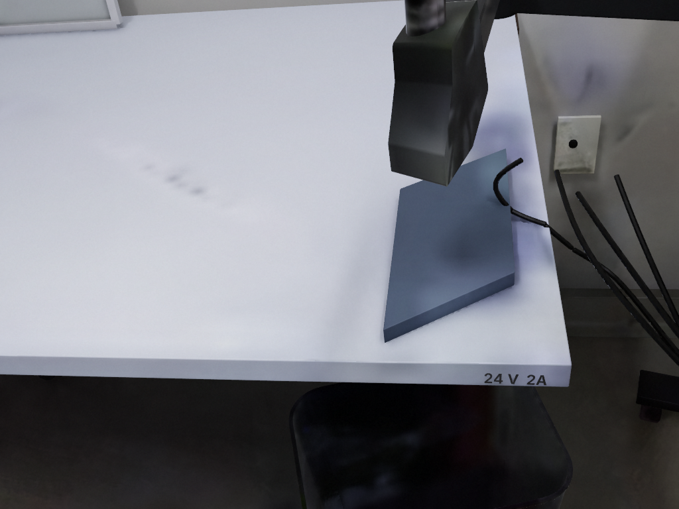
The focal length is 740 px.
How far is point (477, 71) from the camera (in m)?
0.282
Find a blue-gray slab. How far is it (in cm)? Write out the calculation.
Pixel: (426, 272)
Opposite edges: (392, 249), (512, 240)
Span in pixels = √((512 − 392)² + (249 − 240)²) = 120 px
Physical span ≈ 10.8 cm
Depth = focal length × physical span ÷ span in pixels = 740 × 10.8 ÷ 120 = 66.6 cm
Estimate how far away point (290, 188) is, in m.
0.805
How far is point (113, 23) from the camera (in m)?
1.213
